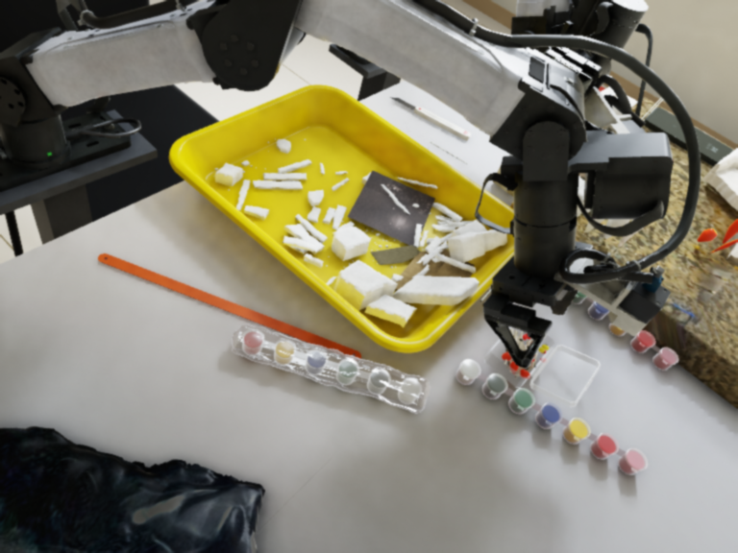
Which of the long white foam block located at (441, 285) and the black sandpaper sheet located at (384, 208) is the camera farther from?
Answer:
The black sandpaper sheet.
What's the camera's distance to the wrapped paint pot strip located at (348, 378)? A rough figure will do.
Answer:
56 cm.
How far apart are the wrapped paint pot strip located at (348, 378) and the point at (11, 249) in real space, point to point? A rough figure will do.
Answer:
136 cm.
